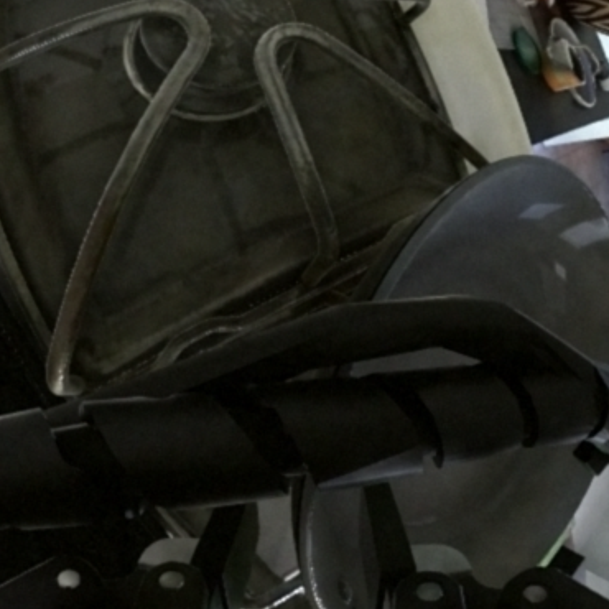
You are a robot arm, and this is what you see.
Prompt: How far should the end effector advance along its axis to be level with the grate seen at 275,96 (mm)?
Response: 23 mm.

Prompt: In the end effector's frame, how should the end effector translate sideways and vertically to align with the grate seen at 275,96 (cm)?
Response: Left by 1.2 cm, up by 12.1 cm.

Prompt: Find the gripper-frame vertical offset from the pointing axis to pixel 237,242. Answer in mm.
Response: Up by 77 mm.

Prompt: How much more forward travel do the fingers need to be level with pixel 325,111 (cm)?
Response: 9.3 cm.

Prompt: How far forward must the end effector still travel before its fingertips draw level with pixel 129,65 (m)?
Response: 0.042 m.

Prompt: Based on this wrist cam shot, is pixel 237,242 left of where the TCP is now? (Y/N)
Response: Y.

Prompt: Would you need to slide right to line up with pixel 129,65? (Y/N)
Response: N.

